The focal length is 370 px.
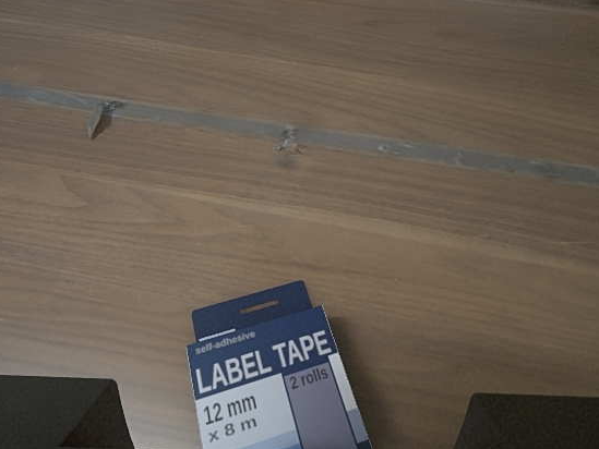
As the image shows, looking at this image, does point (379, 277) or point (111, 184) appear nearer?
point (379, 277)

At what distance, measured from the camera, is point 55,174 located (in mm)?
295

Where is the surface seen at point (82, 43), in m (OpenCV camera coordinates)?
(-0.224, -0.188, 0.375)

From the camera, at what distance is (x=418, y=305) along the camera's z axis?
0.834ft

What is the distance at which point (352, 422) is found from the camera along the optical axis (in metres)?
0.19

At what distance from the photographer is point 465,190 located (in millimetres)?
302

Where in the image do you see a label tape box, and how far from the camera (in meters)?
(271, 350), 0.201 meters

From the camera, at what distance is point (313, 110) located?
1.114 feet

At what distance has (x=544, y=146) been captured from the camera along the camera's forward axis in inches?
12.91

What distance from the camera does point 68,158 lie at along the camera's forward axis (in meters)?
0.30

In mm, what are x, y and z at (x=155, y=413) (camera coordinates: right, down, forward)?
(-84, 109, 217)

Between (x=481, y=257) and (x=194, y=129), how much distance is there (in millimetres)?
253

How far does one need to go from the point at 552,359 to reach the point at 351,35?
1.122ft

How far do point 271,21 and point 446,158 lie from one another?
0.801ft

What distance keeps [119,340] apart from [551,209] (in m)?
0.33

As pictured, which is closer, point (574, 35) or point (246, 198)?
point (246, 198)

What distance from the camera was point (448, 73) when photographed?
14.59 inches

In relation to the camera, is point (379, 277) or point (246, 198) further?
point (246, 198)
